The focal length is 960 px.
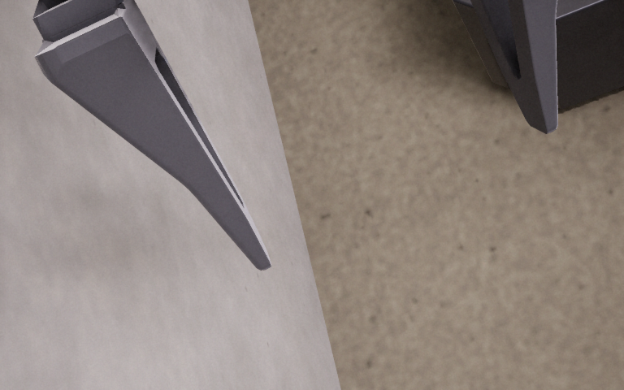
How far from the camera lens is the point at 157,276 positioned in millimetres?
763

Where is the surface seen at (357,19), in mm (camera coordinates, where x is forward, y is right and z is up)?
(1237, 59, 226)

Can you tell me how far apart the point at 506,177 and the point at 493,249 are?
0.280ft

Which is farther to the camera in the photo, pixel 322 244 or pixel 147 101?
pixel 322 244

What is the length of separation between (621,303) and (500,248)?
14.4 centimetres

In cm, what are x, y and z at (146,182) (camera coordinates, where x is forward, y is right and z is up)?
(80.5, -13.9, 1.1)

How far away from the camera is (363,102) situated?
1201 mm

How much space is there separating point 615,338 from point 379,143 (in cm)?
35.9

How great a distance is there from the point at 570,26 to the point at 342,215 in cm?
38.5

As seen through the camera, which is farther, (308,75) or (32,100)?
(308,75)

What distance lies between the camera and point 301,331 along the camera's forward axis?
41.13 inches

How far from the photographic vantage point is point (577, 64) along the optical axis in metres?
0.977

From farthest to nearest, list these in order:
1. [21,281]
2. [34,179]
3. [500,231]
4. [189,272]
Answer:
[500,231], [189,272], [34,179], [21,281]

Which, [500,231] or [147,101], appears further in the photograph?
[500,231]

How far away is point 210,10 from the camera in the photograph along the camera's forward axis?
1.134 metres

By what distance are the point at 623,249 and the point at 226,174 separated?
2.860 feet

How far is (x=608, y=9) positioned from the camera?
0.886 meters

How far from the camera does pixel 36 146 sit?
2.161 feet

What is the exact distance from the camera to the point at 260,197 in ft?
3.516

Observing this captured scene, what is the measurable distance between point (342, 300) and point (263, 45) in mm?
368

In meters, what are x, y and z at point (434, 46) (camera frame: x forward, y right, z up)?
(1.187, 0.151, 0.184)

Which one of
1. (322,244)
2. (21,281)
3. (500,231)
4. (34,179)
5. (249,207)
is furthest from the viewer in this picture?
(322,244)

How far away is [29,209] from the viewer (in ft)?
2.046
